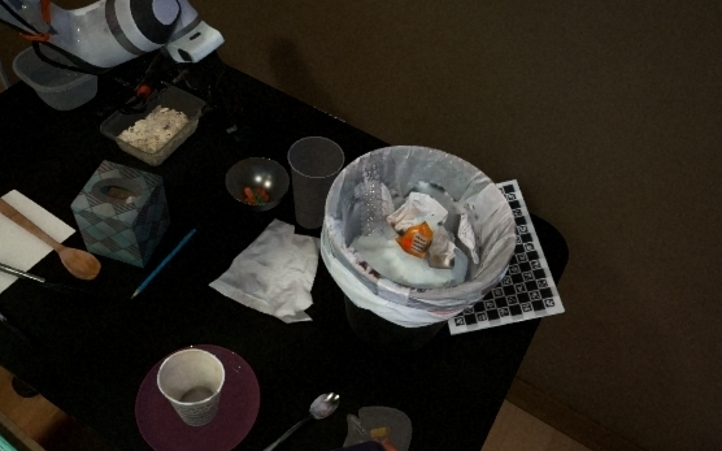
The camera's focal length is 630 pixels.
**How far into the scene is the wooden spoon at 75,261, counting from the camera?
A) 58 cm
B) 110 cm**
B

**If you measured from the camera, would the white patterned paper cup at 191,372 or the small silver metal bowl at 247,169 be closer?
A) the white patterned paper cup
B) the small silver metal bowl**
A

**Which one is deeper in the image, pixel 434,226 or the crumpled white napkin at 281,278?
A) pixel 434,226
B) the crumpled white napkin at 281,278**
B

**Calculate the distance from the wooden spoon at 75,261 to the crumpled white napkin at 281,278.
A) 8 cm
B) 36 cm
C) 4 cm
D) 17 cm**
B

